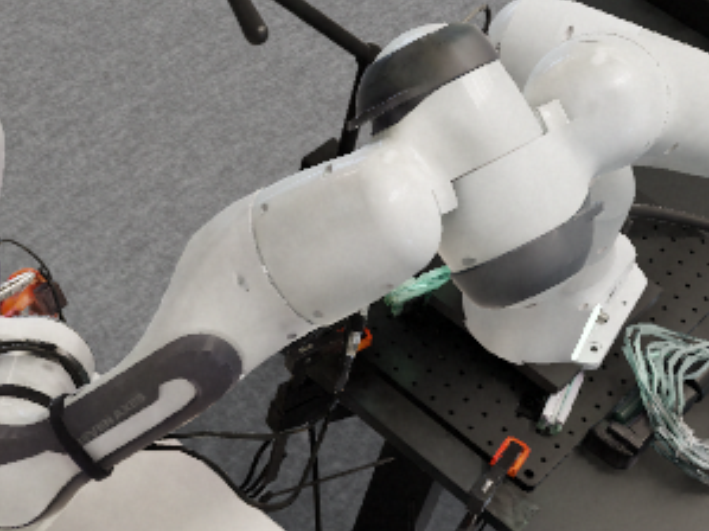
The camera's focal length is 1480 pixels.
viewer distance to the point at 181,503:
5.0 ft
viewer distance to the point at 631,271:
5.6 ft
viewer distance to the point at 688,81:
4.2 ft
